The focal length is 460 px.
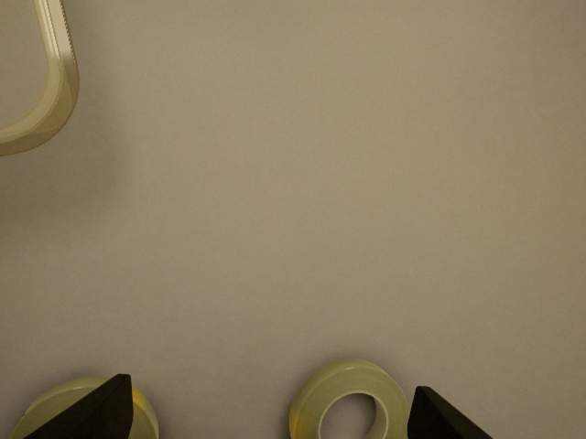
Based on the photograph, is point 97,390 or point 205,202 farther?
point 205,202

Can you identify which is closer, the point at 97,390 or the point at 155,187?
the point at 97,390

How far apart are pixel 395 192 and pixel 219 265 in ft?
0.27

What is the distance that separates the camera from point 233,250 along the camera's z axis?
18.7cm

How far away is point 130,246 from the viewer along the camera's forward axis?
0.580ft

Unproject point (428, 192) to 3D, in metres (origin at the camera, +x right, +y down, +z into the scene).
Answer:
(0.061, -0.012, 0.206)

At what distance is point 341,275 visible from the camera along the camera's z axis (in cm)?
19.9

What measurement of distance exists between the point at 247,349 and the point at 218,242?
0.05 metres

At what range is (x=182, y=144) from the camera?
17.9 cm

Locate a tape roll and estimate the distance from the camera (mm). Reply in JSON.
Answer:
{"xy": [349, 371], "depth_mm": 192}

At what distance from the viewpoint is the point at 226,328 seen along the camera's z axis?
0.619 feet

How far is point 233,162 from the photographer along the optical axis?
184 mm

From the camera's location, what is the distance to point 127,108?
0.567ft

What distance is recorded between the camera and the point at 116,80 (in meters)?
0.17

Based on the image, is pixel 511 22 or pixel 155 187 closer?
pixel 155 187

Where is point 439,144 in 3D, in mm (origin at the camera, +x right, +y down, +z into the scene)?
(65, -34, 205)

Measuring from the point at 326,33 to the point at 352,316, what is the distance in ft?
0.40

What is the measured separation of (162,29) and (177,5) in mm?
11
